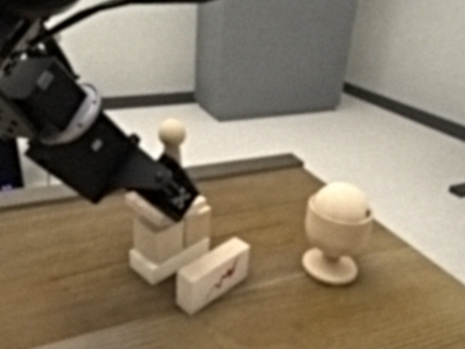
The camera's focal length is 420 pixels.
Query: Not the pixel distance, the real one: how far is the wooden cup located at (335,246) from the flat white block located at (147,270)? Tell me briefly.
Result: My estimate is 141 mm.
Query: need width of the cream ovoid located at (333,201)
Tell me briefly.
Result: About 40 mm, judging by the image.
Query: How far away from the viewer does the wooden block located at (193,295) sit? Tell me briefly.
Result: 284 mm, roughly.
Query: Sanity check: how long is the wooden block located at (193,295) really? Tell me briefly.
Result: Estimated 65 mm.
